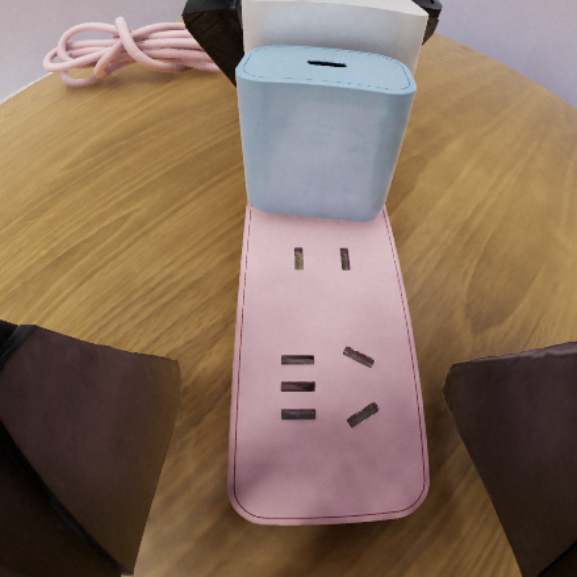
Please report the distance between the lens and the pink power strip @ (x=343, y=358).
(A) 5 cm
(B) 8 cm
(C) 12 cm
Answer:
B
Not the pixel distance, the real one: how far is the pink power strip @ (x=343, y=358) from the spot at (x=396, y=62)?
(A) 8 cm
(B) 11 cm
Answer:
A
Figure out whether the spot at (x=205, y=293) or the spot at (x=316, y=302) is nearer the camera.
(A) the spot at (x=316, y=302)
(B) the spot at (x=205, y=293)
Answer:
A
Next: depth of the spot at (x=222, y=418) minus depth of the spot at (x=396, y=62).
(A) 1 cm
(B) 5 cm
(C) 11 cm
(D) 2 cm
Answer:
D
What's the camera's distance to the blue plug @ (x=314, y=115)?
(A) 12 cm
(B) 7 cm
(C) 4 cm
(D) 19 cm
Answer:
B
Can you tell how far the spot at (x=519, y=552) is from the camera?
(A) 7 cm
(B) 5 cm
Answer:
B
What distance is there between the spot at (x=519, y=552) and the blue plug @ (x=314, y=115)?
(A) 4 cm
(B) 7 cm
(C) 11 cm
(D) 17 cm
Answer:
C
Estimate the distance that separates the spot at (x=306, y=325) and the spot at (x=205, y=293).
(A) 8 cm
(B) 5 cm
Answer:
B
